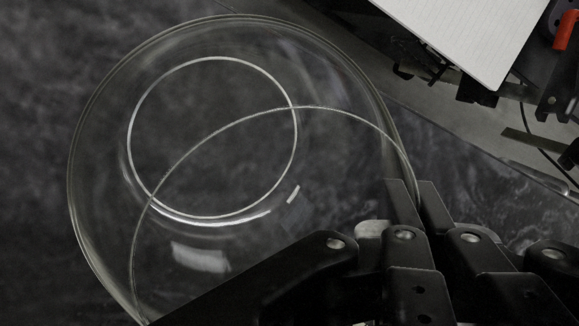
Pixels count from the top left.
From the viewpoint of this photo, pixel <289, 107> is 12.5 cm away.
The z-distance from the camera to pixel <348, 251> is 11.8 cm.
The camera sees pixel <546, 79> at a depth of 51.0 cm.
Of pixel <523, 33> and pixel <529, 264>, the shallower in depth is pixel <529, 264>.
